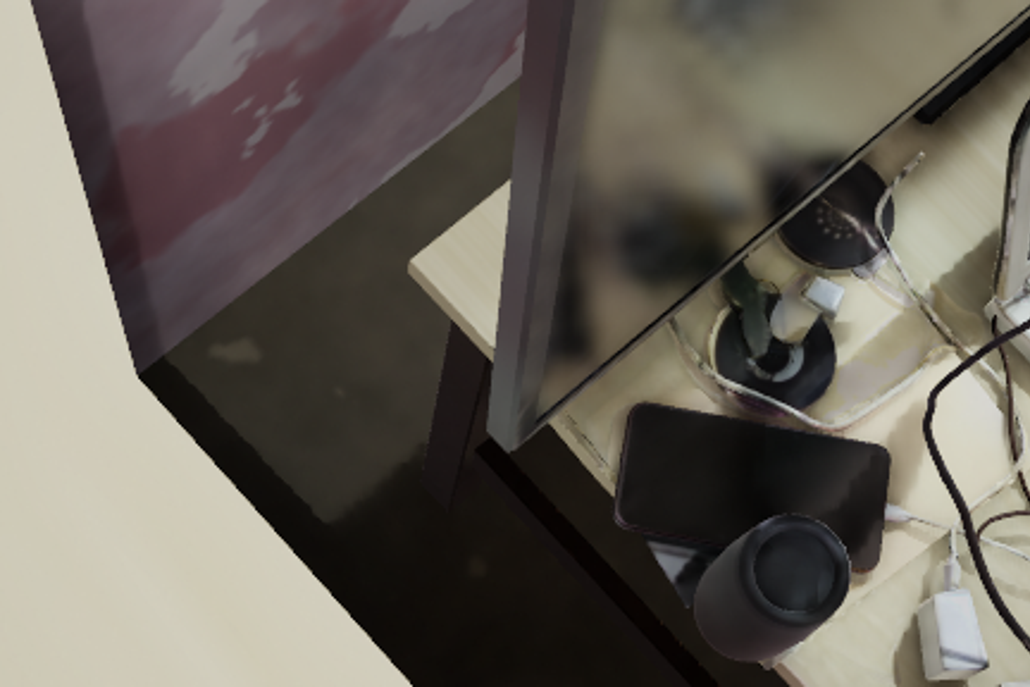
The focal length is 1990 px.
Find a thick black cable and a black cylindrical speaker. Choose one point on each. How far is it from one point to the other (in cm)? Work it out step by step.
Thick black cable: pixel (976, 559), depth ≈ 113.8 cm
Black cylindrical speaker: pixel (783, 592), depth ≈ 105.0 cm
Gap across the image ≈ 11.9 cm
Depth gap = 113.8 - 105.0 = 8.8 cm
Distance = sqrt(gap across the image^2 + depth gap^2) = sqrt(11.9^2 + 8.8^2) = 14.8 cm
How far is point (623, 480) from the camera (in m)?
1.220
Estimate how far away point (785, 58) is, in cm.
97.3
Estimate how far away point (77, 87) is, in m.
1.255
